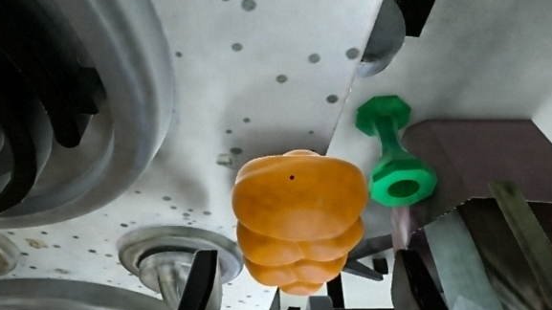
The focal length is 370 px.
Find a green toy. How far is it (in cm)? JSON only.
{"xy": [399, 173], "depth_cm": 70.8}
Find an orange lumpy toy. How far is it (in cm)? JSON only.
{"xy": [280, 242], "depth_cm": 10.3}
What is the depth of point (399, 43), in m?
0.137
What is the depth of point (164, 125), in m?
0.096
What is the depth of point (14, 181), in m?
0.091
